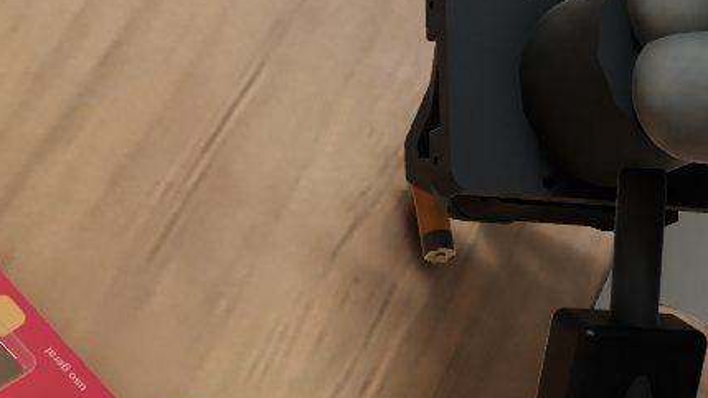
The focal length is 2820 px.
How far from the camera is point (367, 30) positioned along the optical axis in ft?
3.098

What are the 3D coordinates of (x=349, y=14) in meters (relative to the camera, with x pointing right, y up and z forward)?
(-0.002, 0.061, 0.945)

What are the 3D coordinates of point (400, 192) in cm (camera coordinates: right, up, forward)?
(1.5, 0.2, 91.4)

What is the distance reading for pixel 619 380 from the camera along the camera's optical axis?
0.783 m

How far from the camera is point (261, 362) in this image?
857 millimetres

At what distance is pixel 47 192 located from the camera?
857mm

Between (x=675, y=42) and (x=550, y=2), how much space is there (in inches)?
2.68

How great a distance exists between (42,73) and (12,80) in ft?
0.035

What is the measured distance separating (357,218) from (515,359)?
0.067 meters

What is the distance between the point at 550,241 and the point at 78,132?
16.3 centimetres

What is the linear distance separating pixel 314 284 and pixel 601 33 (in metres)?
0.157

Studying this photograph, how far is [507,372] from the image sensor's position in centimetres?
89.3

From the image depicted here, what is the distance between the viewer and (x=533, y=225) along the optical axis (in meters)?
0.930

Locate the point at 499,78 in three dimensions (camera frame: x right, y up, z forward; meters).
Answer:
(0.041, 0.034, 0.801)

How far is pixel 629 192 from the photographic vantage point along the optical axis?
787mm

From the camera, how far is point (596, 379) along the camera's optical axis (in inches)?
30.69

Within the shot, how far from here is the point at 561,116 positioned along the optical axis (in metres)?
0.787
